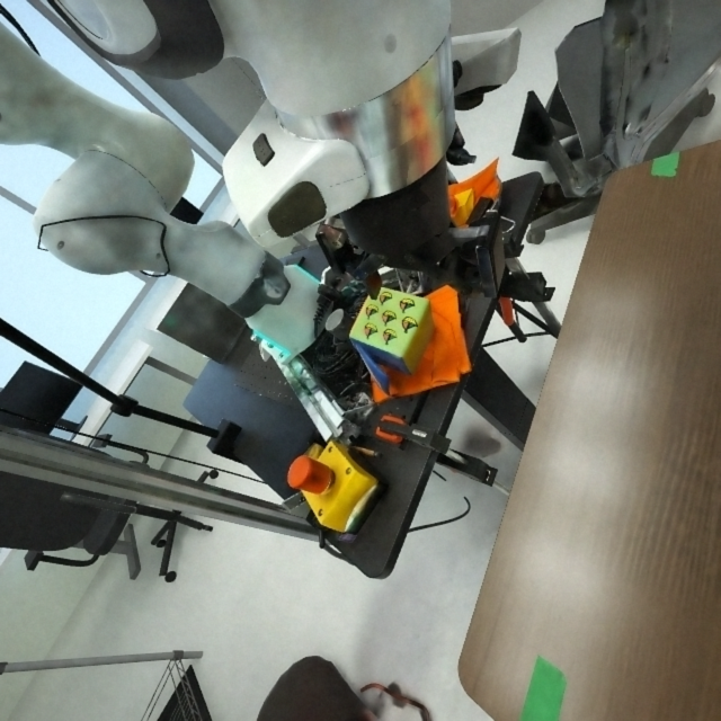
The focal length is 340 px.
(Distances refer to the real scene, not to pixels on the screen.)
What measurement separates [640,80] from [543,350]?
72.9cm

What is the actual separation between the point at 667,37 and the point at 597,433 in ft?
3.417

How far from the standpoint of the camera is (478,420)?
115.8 centimetres

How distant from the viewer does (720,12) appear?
2.272 feet

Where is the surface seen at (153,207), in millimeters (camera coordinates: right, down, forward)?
(-267, -197, 437)

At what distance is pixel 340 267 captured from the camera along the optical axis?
12.36 inches

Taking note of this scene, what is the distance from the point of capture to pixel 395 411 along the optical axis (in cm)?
44.4

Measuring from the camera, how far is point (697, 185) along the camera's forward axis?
376 mm

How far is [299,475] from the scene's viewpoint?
36.8 cm

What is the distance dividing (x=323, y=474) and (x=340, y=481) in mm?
23

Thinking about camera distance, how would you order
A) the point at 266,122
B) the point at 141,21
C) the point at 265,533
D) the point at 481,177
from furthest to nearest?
the point at 265,533
the point at 481,177
the point at 266,122
the point at 141,21

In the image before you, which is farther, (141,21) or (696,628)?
(696,628)

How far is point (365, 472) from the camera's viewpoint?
393 millimetres

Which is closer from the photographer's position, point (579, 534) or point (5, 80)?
point (579, 534)

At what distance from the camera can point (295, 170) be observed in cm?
15.7

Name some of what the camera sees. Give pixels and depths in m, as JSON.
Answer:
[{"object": "colourful cube", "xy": [383, 323], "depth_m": 0.395}, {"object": "yellow box", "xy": [345, 479], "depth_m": 0.384}]

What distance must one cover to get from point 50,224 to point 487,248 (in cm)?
45.4

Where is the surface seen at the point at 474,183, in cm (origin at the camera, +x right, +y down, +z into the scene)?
(18.6, -28.8, 54.9)
